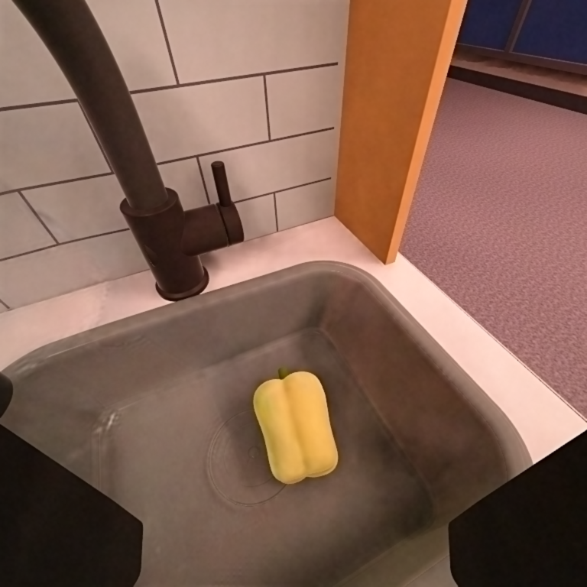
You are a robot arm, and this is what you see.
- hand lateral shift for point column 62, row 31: Left 0.08 meters.
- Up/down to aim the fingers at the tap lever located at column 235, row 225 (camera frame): Up.
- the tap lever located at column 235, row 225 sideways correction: Left 0.04 meters.
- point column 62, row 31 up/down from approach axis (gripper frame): Up 0.15 meters.
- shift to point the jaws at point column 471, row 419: Right 0.09 meters; up 0.01 meters.
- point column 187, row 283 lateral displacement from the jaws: Left 0.07 meters.
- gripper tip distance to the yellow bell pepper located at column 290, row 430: 0.10 meters.
